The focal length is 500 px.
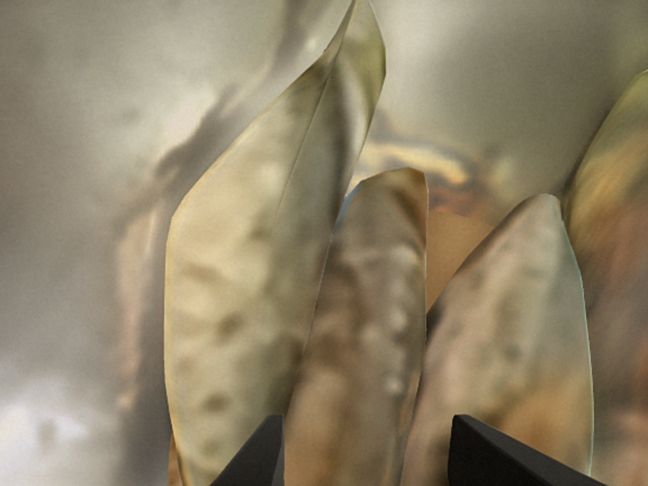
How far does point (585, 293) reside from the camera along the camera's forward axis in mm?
118

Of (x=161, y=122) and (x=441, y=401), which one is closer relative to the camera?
(x=441, y=401)

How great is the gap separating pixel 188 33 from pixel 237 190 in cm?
4.4

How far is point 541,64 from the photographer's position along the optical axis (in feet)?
0.409

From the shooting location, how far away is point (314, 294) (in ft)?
0.403

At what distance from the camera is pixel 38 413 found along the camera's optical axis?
4.73 inches

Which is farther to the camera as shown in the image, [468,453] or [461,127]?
[461,127]

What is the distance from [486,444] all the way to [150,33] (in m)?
0.119

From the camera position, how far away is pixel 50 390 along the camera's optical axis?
4.82 inches

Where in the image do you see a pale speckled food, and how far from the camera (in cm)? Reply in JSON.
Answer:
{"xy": [266, 295], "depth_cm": 11.5}

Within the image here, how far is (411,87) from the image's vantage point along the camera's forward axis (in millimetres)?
134

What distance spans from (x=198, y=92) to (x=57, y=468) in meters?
0.102

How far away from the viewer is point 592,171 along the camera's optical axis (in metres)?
0.119

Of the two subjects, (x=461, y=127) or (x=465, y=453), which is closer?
(x=465, y=453)

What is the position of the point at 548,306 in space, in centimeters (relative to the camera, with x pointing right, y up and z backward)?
(4.9, -1.4, -11.2)

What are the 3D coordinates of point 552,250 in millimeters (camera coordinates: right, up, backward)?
(53, -2, -120)

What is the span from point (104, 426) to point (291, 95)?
98 mm

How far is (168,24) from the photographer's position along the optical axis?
0.412 feet
